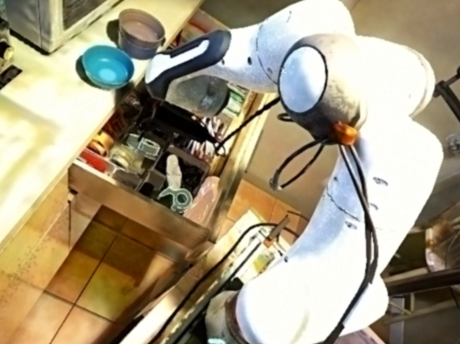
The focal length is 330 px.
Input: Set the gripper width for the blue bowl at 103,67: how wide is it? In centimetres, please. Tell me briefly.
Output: To grasp the blue bowl at 103,67, the gripper must open about 12.0 centimeters.
